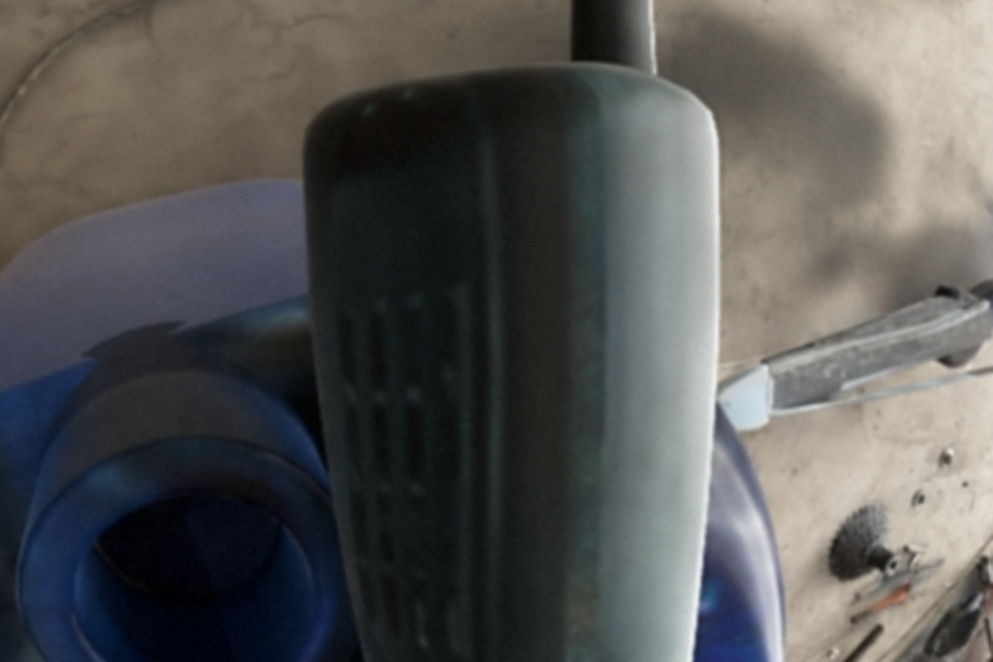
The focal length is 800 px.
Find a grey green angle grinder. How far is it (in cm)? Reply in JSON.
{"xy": [494, 283], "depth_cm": 8.5}
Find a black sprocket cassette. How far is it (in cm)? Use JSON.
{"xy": [863, 546], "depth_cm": 88.1}
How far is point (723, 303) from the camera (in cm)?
70.8
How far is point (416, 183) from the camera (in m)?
0.088
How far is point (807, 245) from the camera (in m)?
0.730
